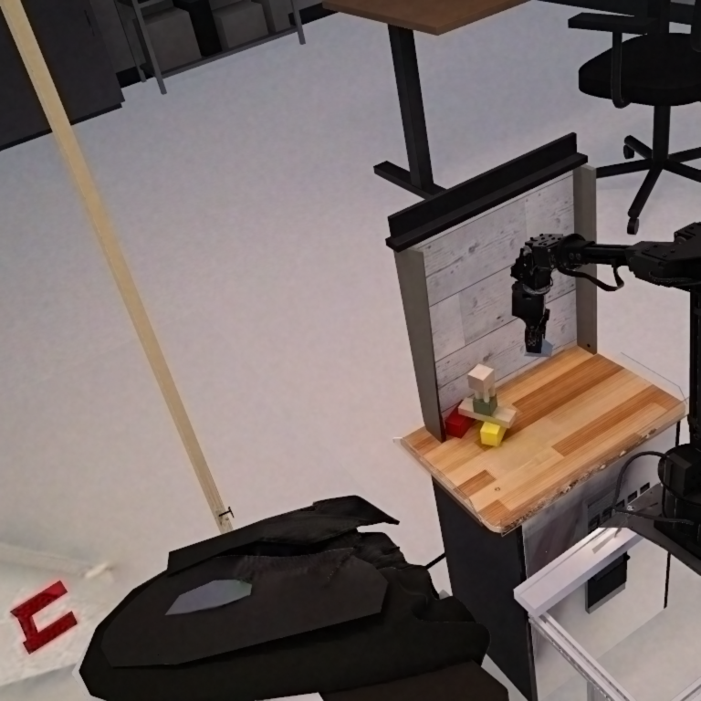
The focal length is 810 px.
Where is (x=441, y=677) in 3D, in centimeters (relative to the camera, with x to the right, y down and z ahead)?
(11.8, 42.4, 104.6)

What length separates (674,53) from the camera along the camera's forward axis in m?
2.663

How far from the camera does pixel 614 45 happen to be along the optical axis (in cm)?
240.8

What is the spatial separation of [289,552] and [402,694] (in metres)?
0.264

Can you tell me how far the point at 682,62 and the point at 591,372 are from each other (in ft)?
5.476

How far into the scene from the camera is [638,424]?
1.267 meters

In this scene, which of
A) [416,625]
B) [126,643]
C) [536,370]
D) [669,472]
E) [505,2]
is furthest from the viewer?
[505,2]

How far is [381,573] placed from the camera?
1.129m

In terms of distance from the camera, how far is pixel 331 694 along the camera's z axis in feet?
3.466

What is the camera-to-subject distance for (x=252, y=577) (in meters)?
1.175

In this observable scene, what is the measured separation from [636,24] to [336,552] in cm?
187.7

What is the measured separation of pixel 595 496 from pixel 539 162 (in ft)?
1.726

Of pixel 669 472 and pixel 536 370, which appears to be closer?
pixel 669 472

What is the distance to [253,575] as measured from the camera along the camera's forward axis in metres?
1.177

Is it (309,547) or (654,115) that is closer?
(309,547)

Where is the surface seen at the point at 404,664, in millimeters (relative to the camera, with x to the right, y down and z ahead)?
(71, 409, 1052)

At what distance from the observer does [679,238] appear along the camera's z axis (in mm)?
909
